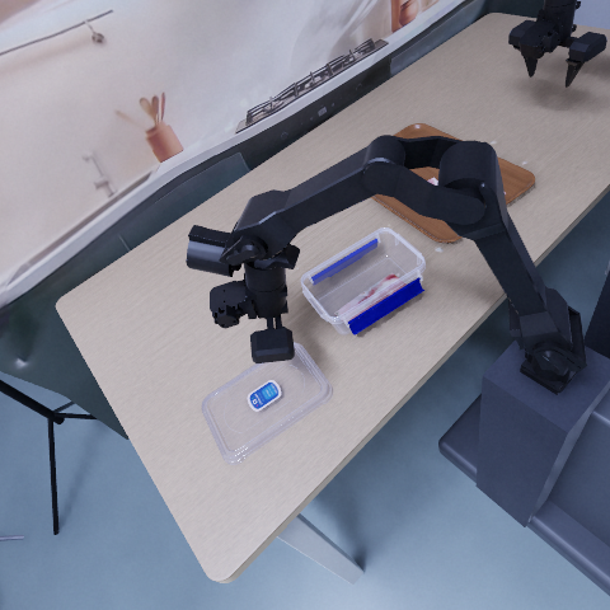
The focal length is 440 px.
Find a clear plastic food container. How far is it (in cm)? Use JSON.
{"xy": [350, 264], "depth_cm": 86.7}
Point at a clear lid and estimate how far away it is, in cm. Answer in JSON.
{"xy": [296, 385], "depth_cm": 75.2}
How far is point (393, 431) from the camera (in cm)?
144.1
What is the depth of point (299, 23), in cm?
106.9
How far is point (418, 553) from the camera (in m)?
1.215
